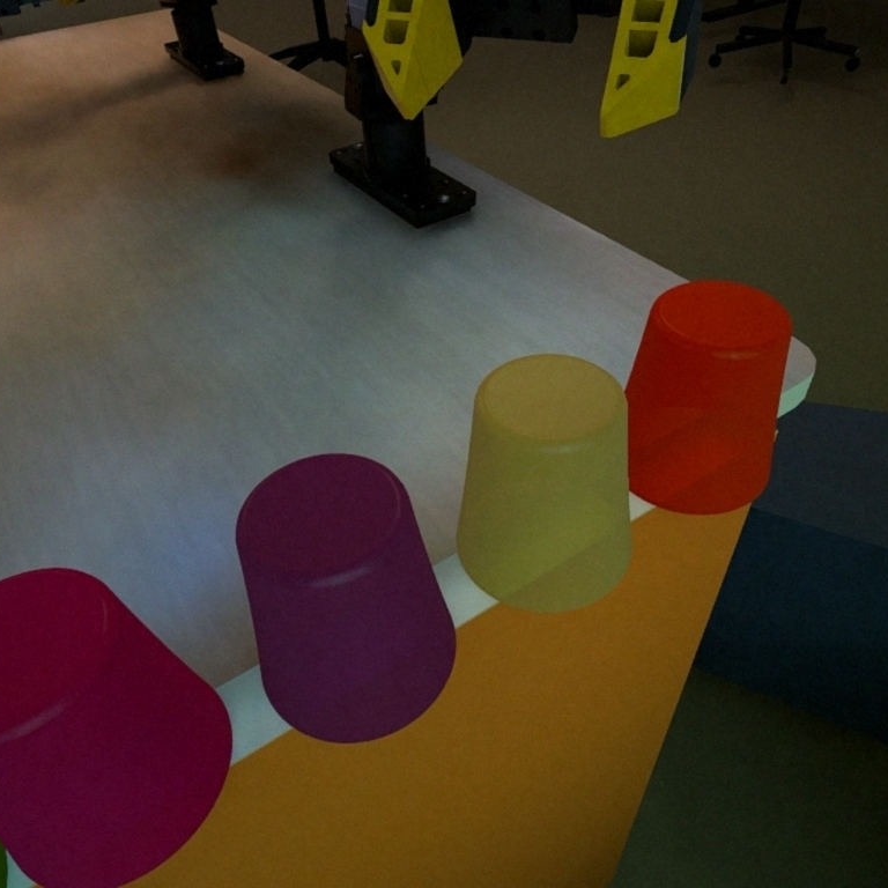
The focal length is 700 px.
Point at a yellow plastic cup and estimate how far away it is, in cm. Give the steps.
Pixel: (546, 546)
Edge pixels: (544, 353), (544, 612)
Apparent span = 612 - 353 = 259 px
True span ≈ 10.4 cm
Depth = focal length × true span / apparent span = 700 × 10.4 / 259 = 28.1 cm
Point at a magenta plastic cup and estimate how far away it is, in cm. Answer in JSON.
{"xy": [75, 771], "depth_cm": 19.0}
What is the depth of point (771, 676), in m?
1.036
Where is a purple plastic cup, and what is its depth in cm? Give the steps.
Pixel: (349, 682)
Edge pixels: (320, 454), (374, 739)
Apparent span = √((374 - 320)² + (739 - 454)²) = 290 px
True span ≈ 10.4 cm
Depth = focal length × true span / apparent span = 700 × 10.4 / 290 = 25.1 cm
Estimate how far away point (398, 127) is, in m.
0.667
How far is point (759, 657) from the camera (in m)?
1.021
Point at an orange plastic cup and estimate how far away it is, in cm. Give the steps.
Pixel: (702, 417)
Edge pixels: (684, 513), (721, 281)
Apparent span = √((721 - 684)² + (513 - 281)²) = 235 px
True span ≈ 10.4 cm
Depth = focal length × true span / apparent span = 700 × 10.4 / 235 = 31.0 cm
